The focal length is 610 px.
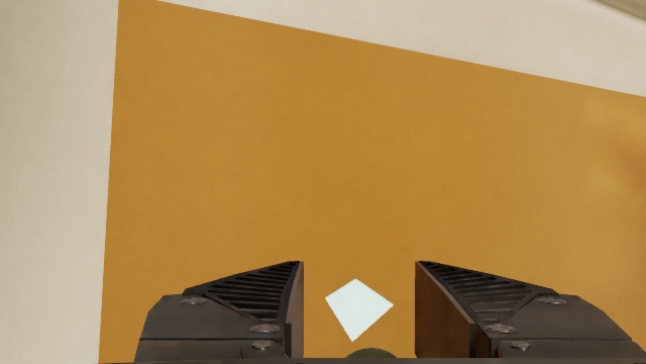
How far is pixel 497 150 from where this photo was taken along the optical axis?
188 mm

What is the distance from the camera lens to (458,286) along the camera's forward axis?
0.143 m

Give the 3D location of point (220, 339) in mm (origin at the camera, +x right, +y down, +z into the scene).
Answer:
(-17, 26, 102)

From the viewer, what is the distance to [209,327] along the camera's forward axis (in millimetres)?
108

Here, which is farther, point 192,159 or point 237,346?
point 192,159

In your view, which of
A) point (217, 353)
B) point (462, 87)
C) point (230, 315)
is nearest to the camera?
point (217, 353)

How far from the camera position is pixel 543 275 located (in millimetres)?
189

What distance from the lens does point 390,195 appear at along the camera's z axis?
0.619 feet

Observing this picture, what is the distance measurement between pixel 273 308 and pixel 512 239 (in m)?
0.095

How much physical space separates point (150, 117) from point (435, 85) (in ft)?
0.291

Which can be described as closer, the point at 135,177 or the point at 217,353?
the point at 217,353

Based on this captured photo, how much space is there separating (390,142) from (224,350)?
10.7cm

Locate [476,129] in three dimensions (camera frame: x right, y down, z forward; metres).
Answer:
(0.048, -0.016, 0.188)

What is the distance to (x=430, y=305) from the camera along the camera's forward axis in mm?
153

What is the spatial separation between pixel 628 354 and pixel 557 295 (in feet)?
0.137

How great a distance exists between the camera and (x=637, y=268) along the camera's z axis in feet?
0.620

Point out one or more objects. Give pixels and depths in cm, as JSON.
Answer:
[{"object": "pale four-sided plate", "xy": [357, 308], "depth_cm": 18.8}]

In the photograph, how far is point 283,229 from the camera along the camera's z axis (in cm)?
18.9
